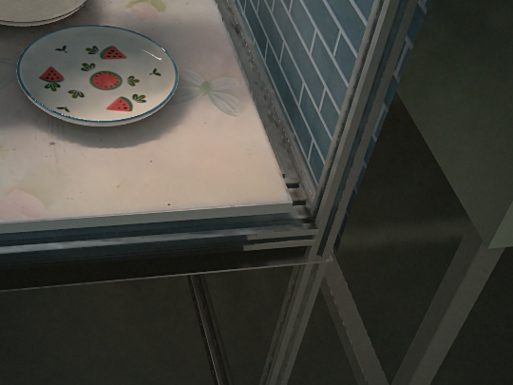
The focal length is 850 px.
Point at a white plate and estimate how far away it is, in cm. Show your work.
Pixel: (109, 75)
Opposite edges: (17, 75), (178, 75)
Size in pixels = 178 - 17 = 161 px
Real size ≈ 20.8 cm
Distance = focal length * real size / size in pixels = 850 * 20.8 / 161 = 109.8 cm
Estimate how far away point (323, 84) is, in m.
1.036
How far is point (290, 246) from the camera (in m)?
1.018
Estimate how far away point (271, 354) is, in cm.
122.1
